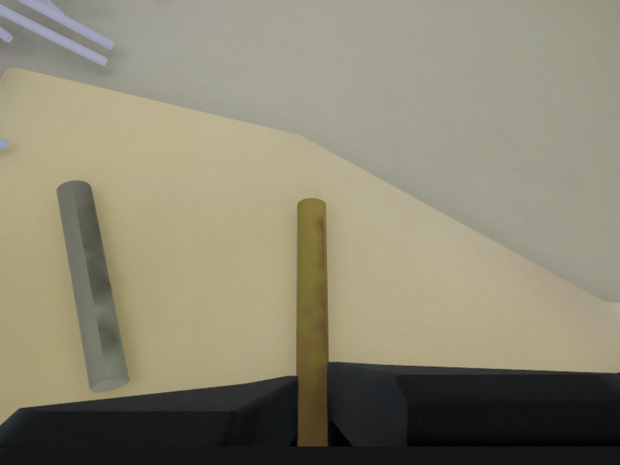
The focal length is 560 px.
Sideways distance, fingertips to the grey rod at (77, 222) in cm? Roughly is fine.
left by 5 cm

